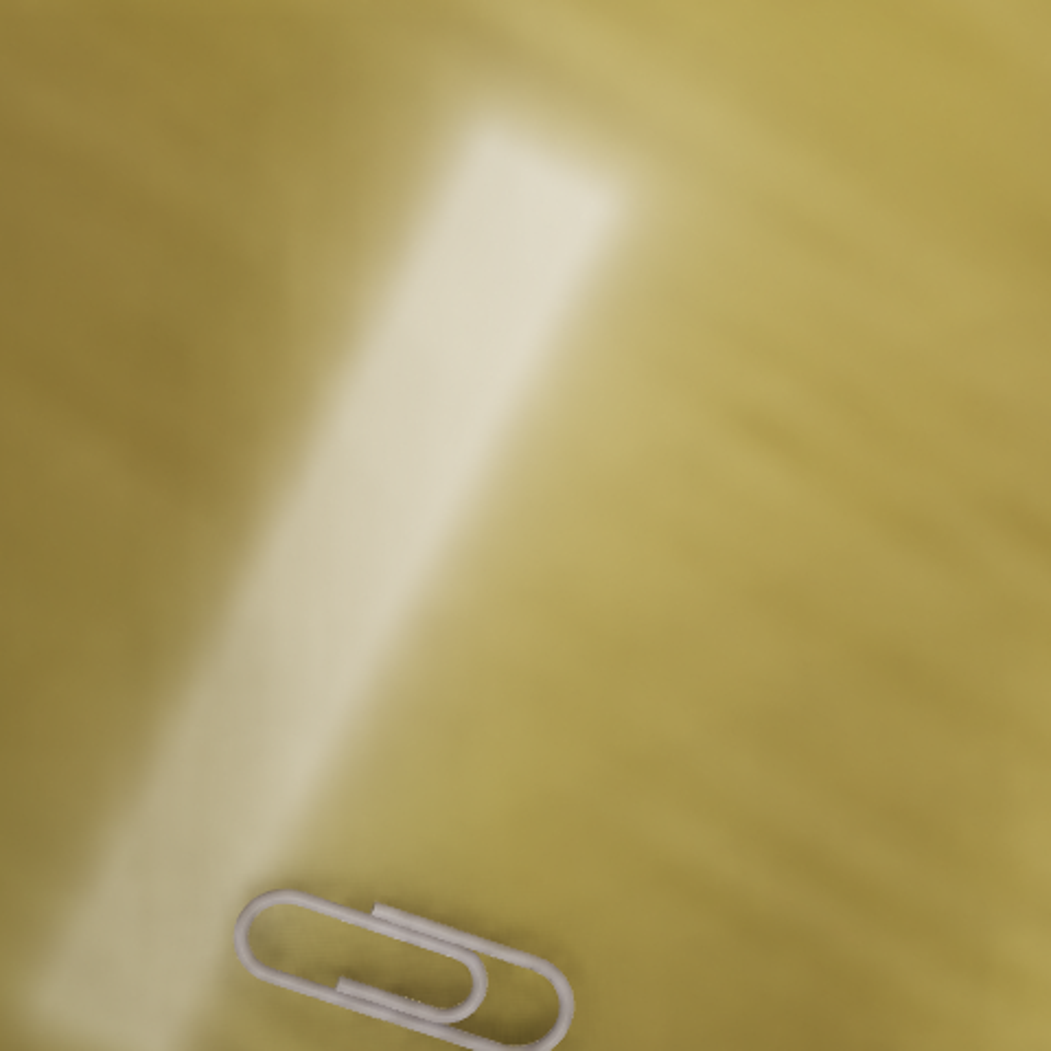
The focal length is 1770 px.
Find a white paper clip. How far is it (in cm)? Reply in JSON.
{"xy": [430, 940], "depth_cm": 14.2}
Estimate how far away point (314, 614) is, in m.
0.14
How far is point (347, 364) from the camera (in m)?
0.14
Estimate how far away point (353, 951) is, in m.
0.14
